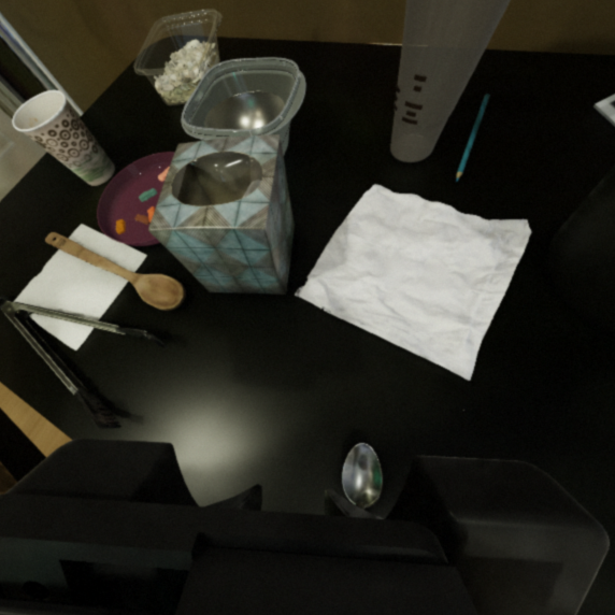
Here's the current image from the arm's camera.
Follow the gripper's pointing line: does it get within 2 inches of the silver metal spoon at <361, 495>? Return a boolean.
false
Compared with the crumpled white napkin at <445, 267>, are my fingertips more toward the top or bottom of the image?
bottom
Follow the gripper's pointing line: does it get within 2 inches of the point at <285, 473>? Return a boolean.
false
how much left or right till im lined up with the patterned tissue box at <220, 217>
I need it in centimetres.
left 6.7
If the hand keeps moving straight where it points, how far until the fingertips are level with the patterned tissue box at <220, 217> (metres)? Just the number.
0.131
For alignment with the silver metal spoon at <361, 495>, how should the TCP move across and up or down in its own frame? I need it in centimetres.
right 6.3 / down 10.5
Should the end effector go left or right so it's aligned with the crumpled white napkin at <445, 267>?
right
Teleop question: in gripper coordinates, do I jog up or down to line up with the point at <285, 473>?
down
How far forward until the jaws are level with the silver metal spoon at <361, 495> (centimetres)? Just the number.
8.9
